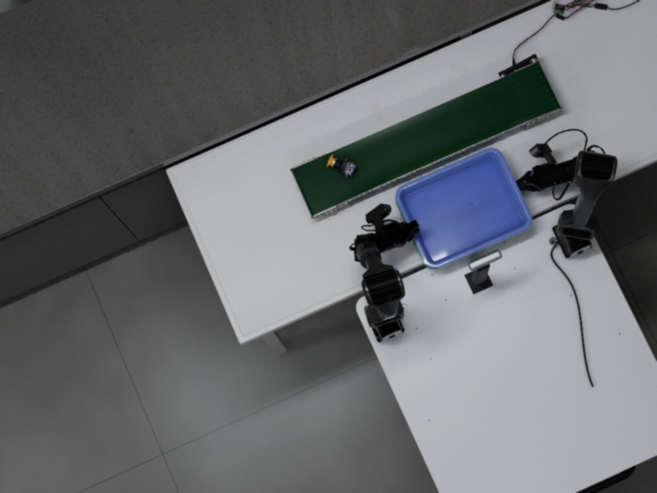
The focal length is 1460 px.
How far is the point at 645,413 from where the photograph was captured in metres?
3.922

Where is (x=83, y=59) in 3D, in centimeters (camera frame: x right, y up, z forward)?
(-69.1, 52.6, 410.1)

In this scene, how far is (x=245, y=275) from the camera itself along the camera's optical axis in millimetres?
4052

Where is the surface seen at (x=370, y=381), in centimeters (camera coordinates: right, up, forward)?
(13.6, -43.8, 472.1)

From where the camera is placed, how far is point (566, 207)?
4.042 metres

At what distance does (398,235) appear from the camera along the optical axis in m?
3.873

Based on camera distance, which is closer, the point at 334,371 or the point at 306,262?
the point at 306,262

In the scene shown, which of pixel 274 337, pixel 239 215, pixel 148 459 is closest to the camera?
pixel 239 215

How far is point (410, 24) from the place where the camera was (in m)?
4.068

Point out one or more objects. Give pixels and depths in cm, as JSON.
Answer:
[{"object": "push button", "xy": [350, 169], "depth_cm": 399.1}, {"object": "conveyor belt", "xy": [319, 191], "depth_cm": 401.5}, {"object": "blue tray", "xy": [451, 217], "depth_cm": 400.2}]

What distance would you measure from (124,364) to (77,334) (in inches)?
7.47

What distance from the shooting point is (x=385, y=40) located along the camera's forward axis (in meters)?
4.063

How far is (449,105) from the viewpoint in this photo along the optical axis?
4.042 metres

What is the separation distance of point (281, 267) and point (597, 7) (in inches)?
45.60

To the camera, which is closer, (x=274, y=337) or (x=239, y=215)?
(x=239, y=215)

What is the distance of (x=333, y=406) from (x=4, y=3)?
1.633 meters

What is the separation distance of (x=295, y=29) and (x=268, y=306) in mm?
778

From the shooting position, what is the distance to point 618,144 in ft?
13.330
